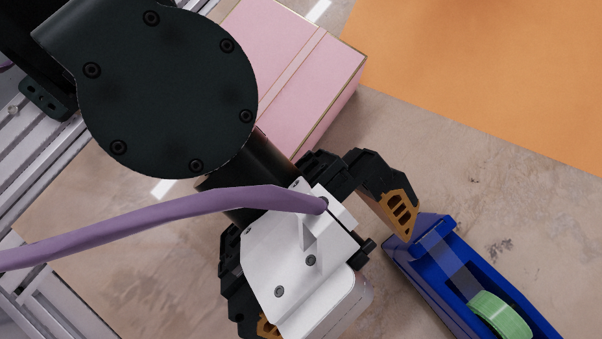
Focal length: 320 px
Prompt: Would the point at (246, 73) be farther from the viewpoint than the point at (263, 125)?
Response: No

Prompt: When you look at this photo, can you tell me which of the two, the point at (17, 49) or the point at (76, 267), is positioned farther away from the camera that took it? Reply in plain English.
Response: Farther: the point at (76, 267)

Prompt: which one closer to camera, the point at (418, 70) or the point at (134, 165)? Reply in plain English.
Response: It's the point at (134, 165).

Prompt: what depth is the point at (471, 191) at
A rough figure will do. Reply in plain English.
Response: The depth is 35 cm.

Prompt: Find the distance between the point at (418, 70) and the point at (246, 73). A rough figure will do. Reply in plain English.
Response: Looks like 32 cm.

